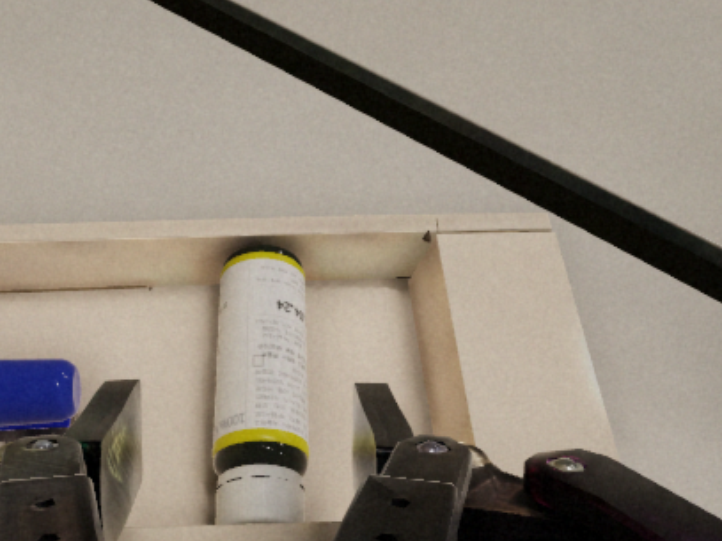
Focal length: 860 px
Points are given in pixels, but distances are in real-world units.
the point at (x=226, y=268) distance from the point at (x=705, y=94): 19 cm
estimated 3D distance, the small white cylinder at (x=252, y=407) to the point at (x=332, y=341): 5 cm
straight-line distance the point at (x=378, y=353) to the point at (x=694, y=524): 15 cm
